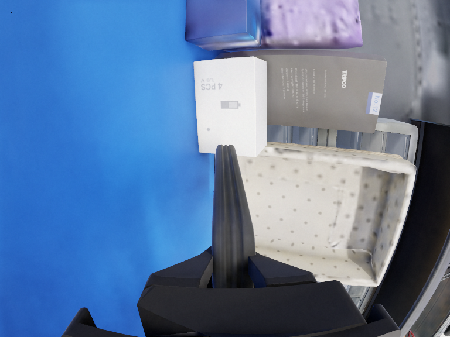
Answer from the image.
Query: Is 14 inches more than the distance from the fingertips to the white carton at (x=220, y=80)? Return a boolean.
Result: True
